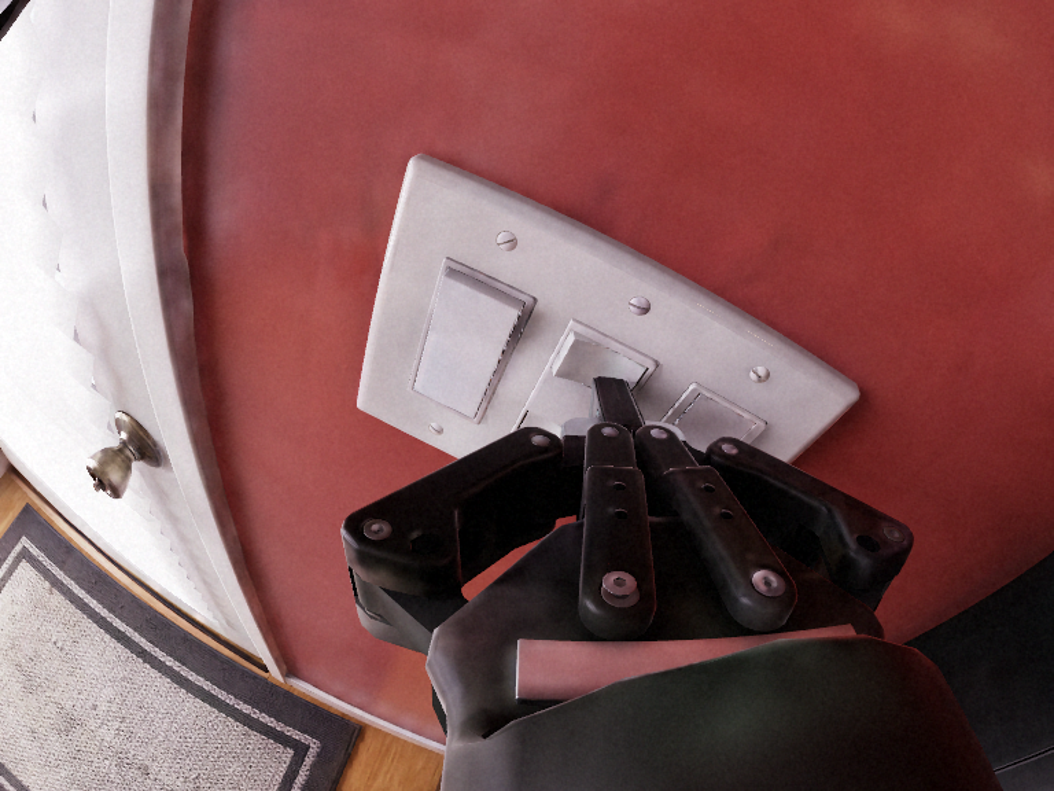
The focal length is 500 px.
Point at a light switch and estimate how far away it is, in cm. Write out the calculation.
Location: (454, 368)
Edge pixels: (429, 329), (499, 359)
Size in the image = √((499 - 429)² + (359 - 329)²) = 76 px
Physical size ≈ 2.7 cm
Depth = focal length · physical size / size in the image = 500 · 2.7 / 76 = 17.8 cm
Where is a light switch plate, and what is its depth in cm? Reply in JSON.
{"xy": [574, 262], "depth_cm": 14.8}
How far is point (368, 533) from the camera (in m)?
0.086
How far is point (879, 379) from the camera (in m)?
0.147
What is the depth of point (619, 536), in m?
0.084
